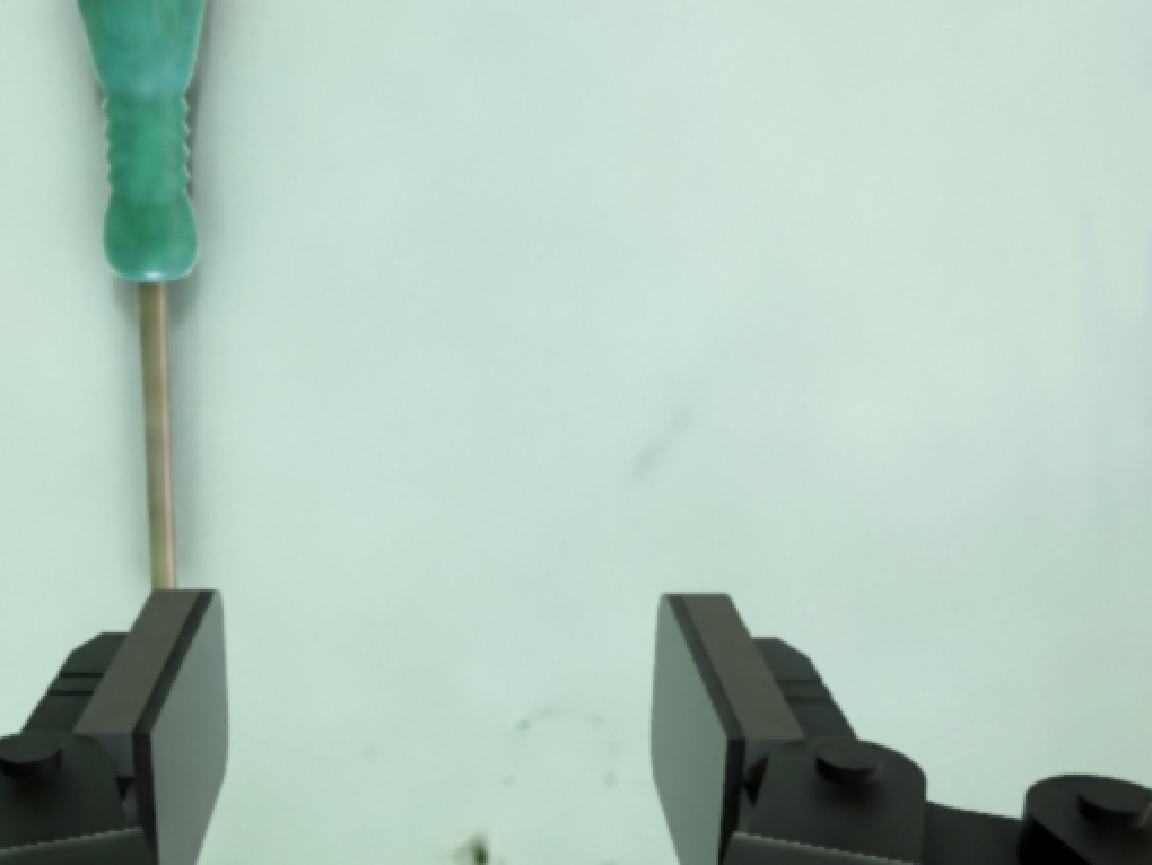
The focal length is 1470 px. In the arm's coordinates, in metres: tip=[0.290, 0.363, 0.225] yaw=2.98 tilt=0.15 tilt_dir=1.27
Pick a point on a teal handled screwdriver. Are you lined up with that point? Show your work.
Teal handled screwdriver: at (147, 116)
Where the gripper would land: (462, 243)
Error right in the image ≈ -0.059 m
Error up in the image ≈ 0.029 m
Image right, in the arm's axes = (cos(yaw), sin(yaw)) = (cos(2.98), sin(2.98)) = (-0.987, 0.161)
Image up, in the arm's axes = (-sin(yaw), cos(yaw)) = (-0.161, -0.987)
Move = error right × image right + error up × image up = -0.059 × (-0.987, 0.161) + 0.029 × (-0.161, -0.987) = (0.054, -0.038) m
New position = tip + move = (0.290, 0.363) + (0.054, -0.038) = (0.344, 0.325) m
Length of the move = √(0.054² + (-0.038)²) = 0.066 m
Lined up (within 0.02 m)? 0.066 ≥ 0.02, so no
